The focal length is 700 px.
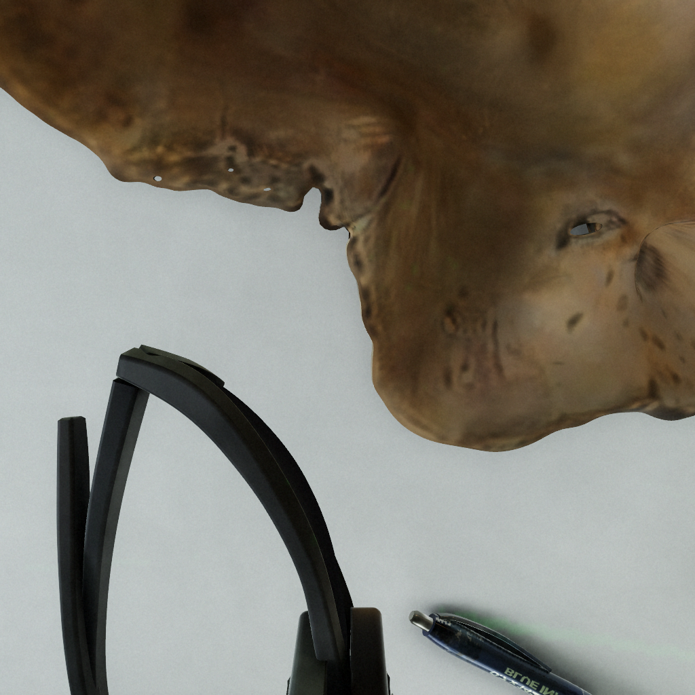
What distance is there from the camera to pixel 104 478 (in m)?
0.141

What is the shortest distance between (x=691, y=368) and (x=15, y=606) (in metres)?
0.235

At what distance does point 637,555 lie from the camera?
0.873 feet

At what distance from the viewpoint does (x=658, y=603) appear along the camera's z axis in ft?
0.889

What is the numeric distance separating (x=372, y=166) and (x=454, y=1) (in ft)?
0.232

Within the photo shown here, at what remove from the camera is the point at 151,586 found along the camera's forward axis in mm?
250

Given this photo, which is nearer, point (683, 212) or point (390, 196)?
point (390, 196)

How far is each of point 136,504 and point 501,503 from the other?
0.130 m

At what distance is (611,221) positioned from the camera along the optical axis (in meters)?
0.214

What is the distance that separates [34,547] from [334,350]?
124 mm

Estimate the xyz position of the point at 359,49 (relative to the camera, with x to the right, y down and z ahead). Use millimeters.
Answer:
(4, -88, 208)

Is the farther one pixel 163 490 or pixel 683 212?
pixel 163 490

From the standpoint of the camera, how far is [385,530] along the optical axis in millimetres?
254

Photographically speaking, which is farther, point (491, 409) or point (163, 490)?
point (163, 490)

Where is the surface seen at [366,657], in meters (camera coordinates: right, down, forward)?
(0.004, 0.059, 0.134)

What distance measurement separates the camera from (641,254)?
8.32 inches

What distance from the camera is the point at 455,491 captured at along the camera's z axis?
10.00 inches
